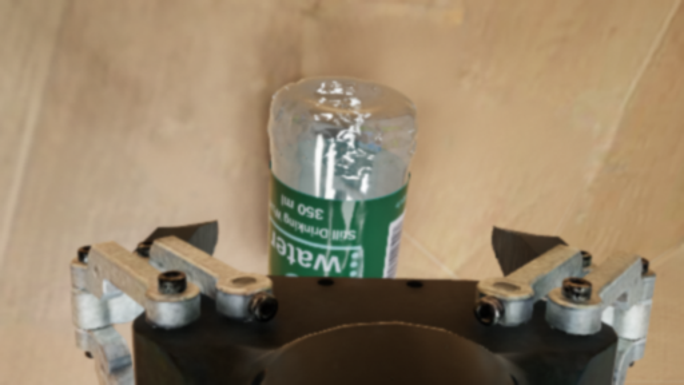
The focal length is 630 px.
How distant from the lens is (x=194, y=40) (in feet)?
0.754

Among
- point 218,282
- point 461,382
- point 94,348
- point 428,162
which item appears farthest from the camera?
point 428,162

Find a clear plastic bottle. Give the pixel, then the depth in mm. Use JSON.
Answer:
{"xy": [357, 157], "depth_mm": 215}

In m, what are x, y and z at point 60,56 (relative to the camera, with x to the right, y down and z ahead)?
(-0.096, -0.046, 0.214)

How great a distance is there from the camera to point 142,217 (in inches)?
9.98

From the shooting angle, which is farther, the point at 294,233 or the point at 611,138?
the point at 611,138

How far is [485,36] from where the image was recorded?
283 millimetres

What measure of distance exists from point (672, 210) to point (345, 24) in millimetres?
276

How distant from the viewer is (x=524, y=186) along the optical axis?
1.110ft

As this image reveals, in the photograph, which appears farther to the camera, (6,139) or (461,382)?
(6,139)

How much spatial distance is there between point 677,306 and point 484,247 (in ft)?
0.710

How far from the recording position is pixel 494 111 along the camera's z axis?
306 millimetres

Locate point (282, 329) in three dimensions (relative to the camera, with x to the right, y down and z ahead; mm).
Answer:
(-11, 26, 117)

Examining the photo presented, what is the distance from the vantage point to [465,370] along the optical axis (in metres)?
0.082

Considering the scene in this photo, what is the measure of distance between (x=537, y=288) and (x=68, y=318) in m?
0.205

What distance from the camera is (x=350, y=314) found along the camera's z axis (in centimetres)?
12.4

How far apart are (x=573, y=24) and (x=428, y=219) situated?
0.118 metres

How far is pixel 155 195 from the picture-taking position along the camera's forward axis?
0.825ft
